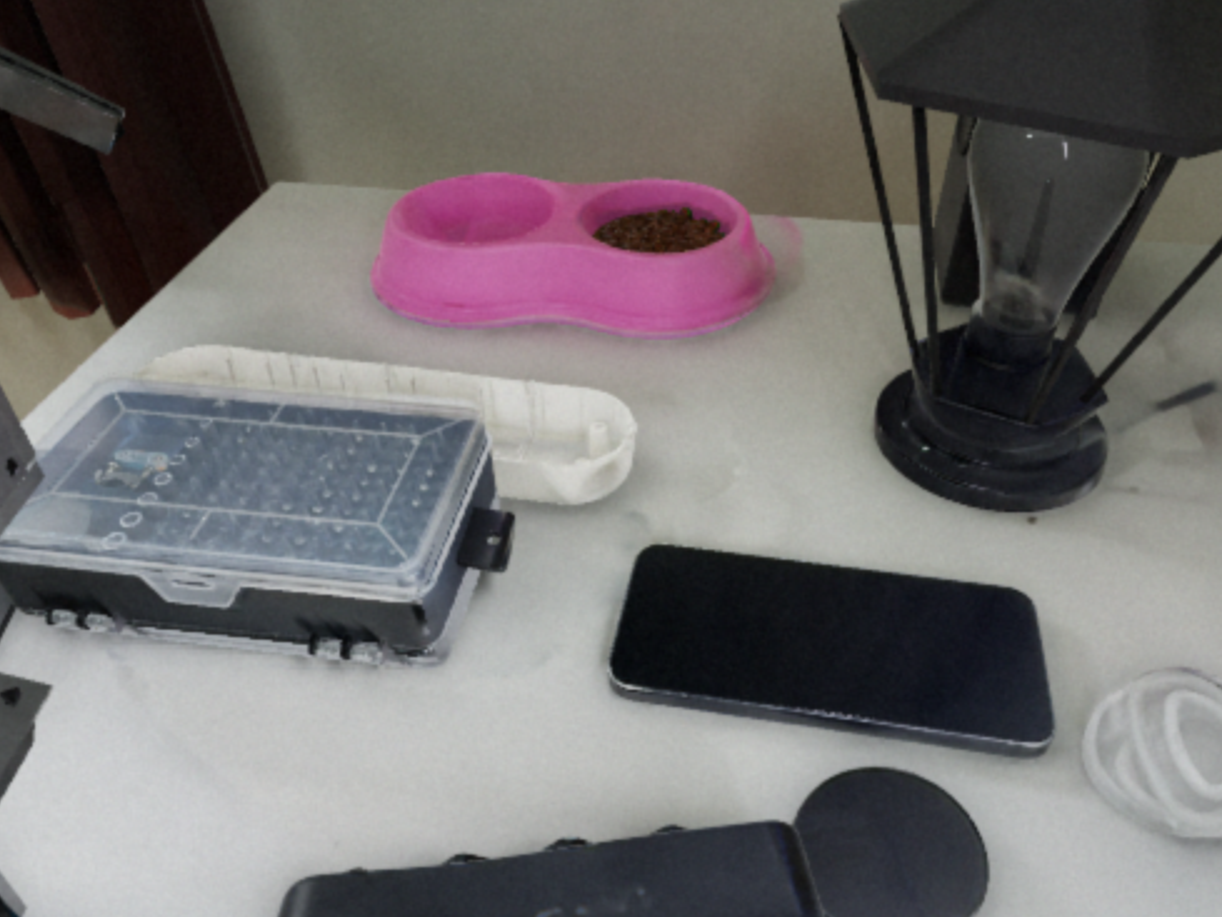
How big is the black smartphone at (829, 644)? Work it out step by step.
Physical span ≈ 14.7 cm
Edge pixels: (620, 614), (1046, 677)
Apparent span = √((1046 − 620)² + (677 − 614)²) = 431 px
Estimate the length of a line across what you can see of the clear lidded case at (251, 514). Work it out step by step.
Physical span ≈ 10.0 cm
Edge pixels: (237, 646), (267, 382)
Apparent span = √((267 − 237)² + (646 − 382)²) = 266 px
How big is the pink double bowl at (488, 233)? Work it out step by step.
Physical span ≈ 21.4 cm
Edge pixels: (380, 247), (774, 264)
Apparent span = √((774 − 380)² + (264 − 247)²) = 394 px
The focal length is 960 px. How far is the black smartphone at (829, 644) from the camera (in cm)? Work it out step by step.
Depth = focal length × physical span / apparent span = 960 × 14.7 / 431 = 32.7 cm
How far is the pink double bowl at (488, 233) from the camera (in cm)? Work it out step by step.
Depth = focal length × physical span / apparent span = 960 × 21.4 / 394 = 52.1 cm
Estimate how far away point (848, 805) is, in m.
0.284
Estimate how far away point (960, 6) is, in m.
0.301
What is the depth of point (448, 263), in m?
0.494
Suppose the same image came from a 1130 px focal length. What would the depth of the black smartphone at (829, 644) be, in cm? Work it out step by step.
Depth = focal length × physical span / apparent span = 1130 × 14.7 / 431 = 38.5 cm
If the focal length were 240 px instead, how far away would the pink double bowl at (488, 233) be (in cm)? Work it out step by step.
Depth = focal length × physical span / apparent span = 240 × 21.4 / 394 = 13.0 cm
